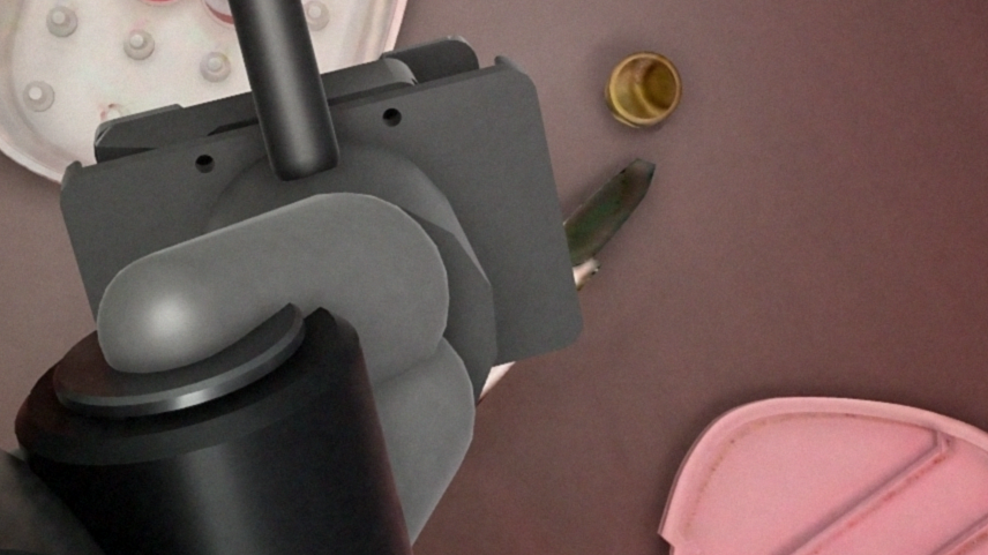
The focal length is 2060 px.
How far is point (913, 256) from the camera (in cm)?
62.2
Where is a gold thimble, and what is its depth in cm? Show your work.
Pixel: (650, 90)
Edges: (615, 117), (671, 62)
Span in the image = sqrt((671 - 615)^2 + (117 - 62)^2) = 78 px
True span: about 2.3 cm
Depth = focal length * true span / span in the image = 2060 * 2.3 / 78 = 60.7 cm
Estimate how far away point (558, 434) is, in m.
0.612
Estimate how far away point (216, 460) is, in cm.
31.3
